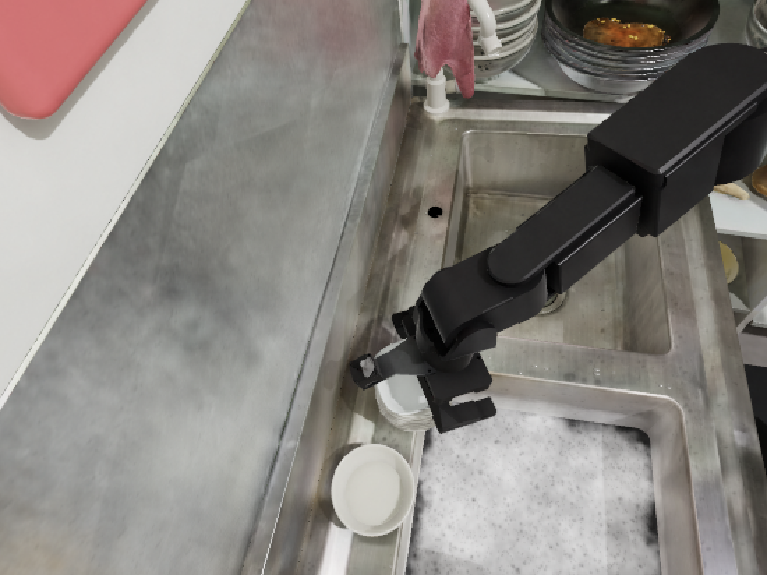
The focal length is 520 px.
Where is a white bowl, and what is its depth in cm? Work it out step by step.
Position in the image: (373, 484)
Endpoints: (330, 489), (414, 489)
Apparent span = 414 - 330 = 84 px
Real span ≈ 9.3 cm
Depth = focal length · real span / apparent span = 520 · 9.3 / 84 = 57.6 cm
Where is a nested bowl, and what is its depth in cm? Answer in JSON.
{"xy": [671, 13], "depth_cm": 92.9}
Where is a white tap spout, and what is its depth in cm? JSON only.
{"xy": [490, 34], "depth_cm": 68.2}
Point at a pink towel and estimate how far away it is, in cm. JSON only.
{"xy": [438, 28], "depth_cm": 72.9}
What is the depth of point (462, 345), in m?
0.477
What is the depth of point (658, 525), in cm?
65.0
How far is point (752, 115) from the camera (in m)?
0.461
